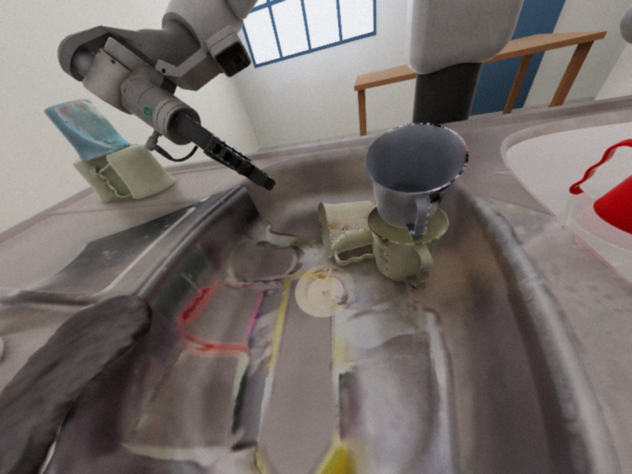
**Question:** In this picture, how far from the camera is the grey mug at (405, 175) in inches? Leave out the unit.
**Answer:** 10.3

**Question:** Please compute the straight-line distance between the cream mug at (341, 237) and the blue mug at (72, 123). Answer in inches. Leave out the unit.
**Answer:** 19.4

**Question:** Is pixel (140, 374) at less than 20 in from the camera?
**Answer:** yes

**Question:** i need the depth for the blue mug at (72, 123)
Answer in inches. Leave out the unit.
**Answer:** 13.7

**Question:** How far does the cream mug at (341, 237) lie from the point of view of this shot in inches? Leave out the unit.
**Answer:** 11.5

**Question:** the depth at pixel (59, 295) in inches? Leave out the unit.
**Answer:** 9.1

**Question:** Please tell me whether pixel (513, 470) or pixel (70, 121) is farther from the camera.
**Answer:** pixel (70, 121)

